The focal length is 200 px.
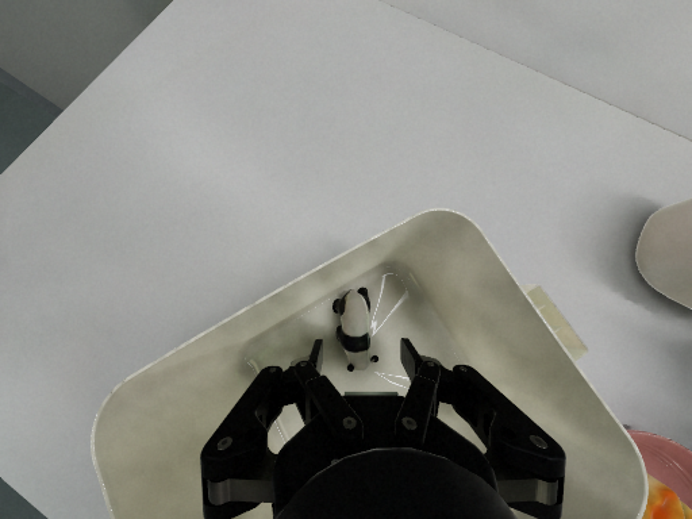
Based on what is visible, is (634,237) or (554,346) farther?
(634,237)

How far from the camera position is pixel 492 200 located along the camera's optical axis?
271 mm

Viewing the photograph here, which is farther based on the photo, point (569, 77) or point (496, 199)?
point (569, 77)

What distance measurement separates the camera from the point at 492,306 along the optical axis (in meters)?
0.144

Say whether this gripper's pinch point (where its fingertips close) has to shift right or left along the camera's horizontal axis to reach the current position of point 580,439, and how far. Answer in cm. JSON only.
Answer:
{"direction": "right", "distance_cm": 13.4}

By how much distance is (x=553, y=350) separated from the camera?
0.117m

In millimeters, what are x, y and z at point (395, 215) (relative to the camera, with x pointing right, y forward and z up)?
(66, 267, 59)

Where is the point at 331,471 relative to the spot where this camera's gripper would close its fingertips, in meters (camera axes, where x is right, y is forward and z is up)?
(-0.018, -0.134, 0.024)

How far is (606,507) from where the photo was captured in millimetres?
106

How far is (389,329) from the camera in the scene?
0.777ft

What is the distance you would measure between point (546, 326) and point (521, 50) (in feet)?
1.477

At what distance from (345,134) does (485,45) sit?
10.87 inches

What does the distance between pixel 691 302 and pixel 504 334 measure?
11.14 inches

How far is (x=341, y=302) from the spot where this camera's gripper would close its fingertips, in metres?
0.050

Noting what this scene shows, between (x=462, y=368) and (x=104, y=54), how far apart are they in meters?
1.148

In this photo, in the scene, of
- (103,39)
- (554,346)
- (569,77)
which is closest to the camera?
(554,346)

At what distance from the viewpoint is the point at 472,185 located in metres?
0.275

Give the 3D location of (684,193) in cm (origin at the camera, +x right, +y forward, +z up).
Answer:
(46.0, 27.3, 8.9)

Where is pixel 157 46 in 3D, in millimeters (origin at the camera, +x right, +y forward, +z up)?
(-298, 317, 336)

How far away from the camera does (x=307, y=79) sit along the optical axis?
1.003 ft

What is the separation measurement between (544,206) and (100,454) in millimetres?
460

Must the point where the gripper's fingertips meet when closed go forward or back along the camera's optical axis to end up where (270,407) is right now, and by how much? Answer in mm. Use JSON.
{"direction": "back", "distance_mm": 65}

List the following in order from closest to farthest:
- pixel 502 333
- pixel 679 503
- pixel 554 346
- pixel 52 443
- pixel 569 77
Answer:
1. pixel 554 346
2. pixel 502 333
3. pixel 679 503
4. pixel 52 443
5. pixel 569 77

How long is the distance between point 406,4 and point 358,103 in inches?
8.32

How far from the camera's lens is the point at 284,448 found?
0.266 ft

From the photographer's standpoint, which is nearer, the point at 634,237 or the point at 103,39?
the point at 634,237

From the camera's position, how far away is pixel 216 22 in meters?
0.325
